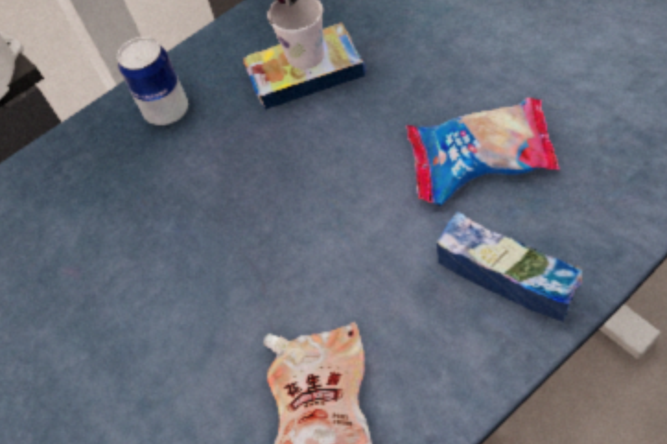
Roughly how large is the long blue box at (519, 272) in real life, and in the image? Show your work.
Real size ≈ 17.2 cm
Endpoints: (440, 236), (572, 296)
Size in pixels = √((572 - 440)² + (296 - 236)²) = 145 px
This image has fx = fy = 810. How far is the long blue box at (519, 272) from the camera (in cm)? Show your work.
Distance from the camera = focal length · real size / size in pixels = 810 · 17.2 / 145 = 96.1 cm
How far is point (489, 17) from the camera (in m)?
1.216
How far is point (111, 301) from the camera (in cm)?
99.1
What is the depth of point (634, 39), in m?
1.180
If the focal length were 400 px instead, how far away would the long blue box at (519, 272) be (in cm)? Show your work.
Distance from the camera = focal length · real size / size in pixels = 400 · 17.2 / 145 = 47.4 cm
